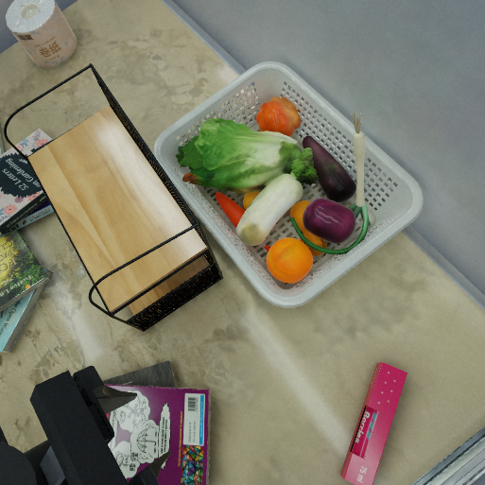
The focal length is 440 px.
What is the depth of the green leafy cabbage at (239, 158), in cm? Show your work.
True size ≈ 17.7 cm
Edges: (184, 145), (291, 170)
Size in the image = √((291 - 184)² + (170 - 145)²) = 110 px
Depth = focal length · true size / size in the image = 440 · 17.7 / 110 = 70.8 cm
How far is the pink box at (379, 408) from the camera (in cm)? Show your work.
True size ≈ 16.0 cm
Edges: (354, 484), (393, 367)
Size in the image = √((393 - 354)² + (484 - 367)²) = 123 px
Depth = focal length · true size / size in the image = 440 · 16.0 / 123 = 57.2 cm
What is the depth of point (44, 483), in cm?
32.4
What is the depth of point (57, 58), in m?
0.938
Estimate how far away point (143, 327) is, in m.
0.709
